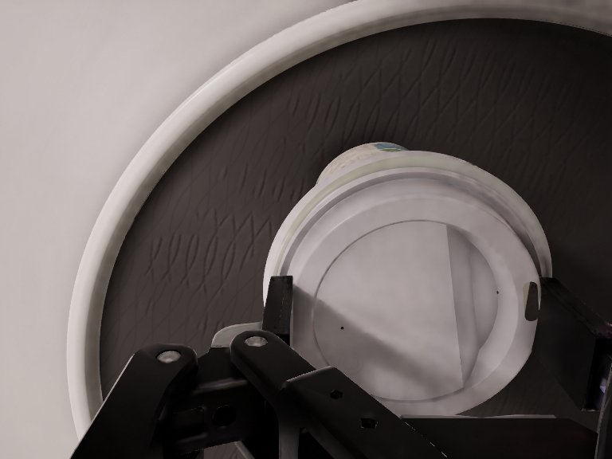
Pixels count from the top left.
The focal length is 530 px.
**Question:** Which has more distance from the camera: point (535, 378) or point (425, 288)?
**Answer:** It would be point (535, 378).

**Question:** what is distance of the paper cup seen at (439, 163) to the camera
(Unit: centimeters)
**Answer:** It's about 15.1 cm away.

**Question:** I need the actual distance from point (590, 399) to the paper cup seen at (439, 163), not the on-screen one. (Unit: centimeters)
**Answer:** About 7.2 cm.

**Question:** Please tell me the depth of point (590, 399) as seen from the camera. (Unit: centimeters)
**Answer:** 13.0 cm or so.

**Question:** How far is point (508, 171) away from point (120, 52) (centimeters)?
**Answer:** About 21.2 cm.

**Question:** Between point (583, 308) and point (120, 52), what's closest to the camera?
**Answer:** Looks like point (583, 308).

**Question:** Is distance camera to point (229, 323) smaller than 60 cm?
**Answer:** yes

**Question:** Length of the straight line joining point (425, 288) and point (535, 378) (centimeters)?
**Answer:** It's about 19.9 cm.

